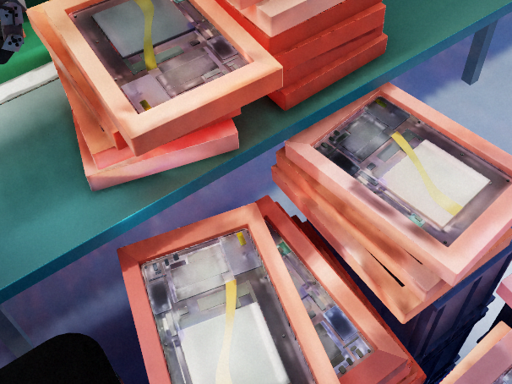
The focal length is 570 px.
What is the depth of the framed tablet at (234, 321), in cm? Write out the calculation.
Actual size ≈ 16.7 cm
Opposite edges: (162, 346), (281, 305)
Size in the image = √((281 − 162)² + (346 − 305)²) = 126 px
Depth = focal length × actual size / size in the image = 570 × 16.7 / 126 = 75.5 cm
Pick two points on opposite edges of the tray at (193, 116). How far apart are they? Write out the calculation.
Actual size ≈ 22.3 cm
Opposite edges: (87, 82), (228, 14)
Size in the image = √((228 − 87)² + (82 − 14)²) = 157 px
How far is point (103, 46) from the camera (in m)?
0.81
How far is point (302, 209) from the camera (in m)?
0.94
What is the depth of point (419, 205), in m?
0.82
